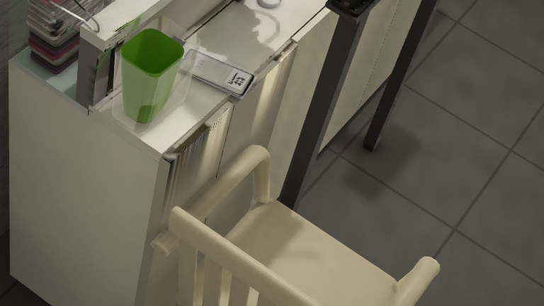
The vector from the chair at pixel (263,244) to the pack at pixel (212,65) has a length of 0.53m.
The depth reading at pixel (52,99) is 2.18m.
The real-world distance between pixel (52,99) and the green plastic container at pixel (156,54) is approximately 0.27m.
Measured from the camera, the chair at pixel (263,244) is 2.55m away.
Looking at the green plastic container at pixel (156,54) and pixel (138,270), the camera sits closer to the green plastic container at pixel (156,54).
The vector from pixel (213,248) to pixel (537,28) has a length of 2.40m.
